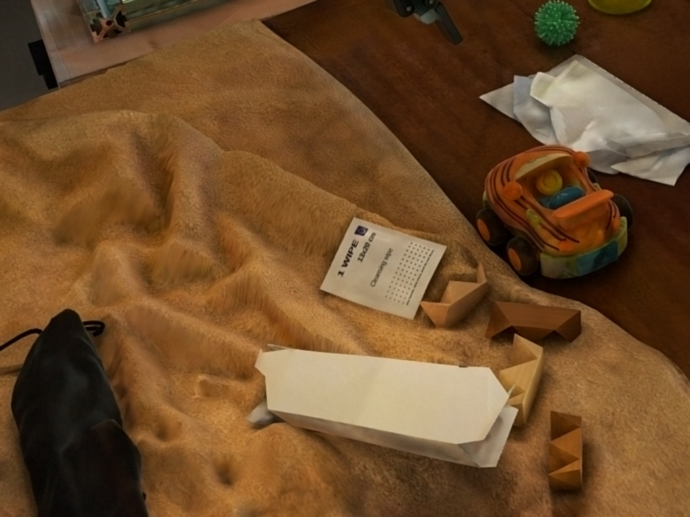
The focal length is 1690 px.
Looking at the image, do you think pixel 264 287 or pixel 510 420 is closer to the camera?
pixel 510 420

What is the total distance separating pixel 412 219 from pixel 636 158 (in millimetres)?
189

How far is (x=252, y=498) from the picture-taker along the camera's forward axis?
1.11 metres

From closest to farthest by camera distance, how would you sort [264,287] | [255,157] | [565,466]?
[565,466] → [264,287] → [255,157]

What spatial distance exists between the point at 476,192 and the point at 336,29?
0.938ft

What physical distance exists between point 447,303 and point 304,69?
14.29 inches

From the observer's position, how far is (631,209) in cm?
128.0

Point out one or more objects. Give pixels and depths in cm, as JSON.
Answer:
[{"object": "green spiky ball", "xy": [560, 30], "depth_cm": 148.0}, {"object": "white paper package", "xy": [461, 394], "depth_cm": 107.7}, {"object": "dark elongated bag", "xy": [64, 446], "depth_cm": 110.8}, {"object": "orange toy car", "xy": [571, 207], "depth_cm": 123.1}, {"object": "sanitizing wipe packet", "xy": [376, 274], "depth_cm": 126.5}, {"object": "white tissue sheet", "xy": [546, 100], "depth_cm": 141.9}]

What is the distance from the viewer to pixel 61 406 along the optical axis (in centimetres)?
113.8

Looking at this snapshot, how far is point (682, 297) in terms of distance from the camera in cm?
123.3

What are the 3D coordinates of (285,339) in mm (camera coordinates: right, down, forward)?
(-43, 59, 1227)

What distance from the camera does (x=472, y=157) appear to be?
1.39 metres

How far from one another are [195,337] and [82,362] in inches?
4.15

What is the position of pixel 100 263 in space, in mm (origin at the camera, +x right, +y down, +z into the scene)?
(-190, 4, 1309)

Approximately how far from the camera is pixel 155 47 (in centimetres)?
166.9

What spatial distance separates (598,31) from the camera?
59.33 inches

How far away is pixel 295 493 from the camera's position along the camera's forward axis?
43.38 inches

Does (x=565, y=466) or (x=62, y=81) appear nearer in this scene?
(x=565, y=466)
